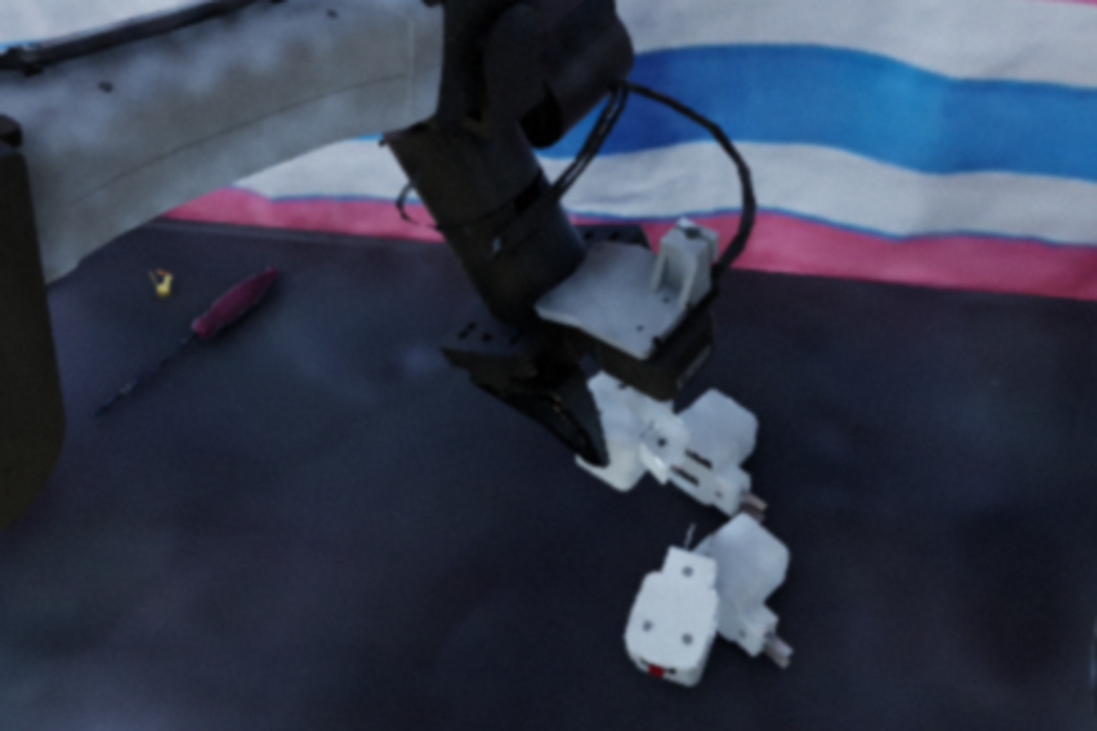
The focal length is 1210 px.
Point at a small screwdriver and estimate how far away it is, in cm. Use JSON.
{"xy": [225, 310], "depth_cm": 81.2}
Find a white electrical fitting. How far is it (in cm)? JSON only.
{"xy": [756, 565], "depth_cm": 65.3}
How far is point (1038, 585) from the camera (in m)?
0.687
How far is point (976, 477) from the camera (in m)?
0.733
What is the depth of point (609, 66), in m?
0.582
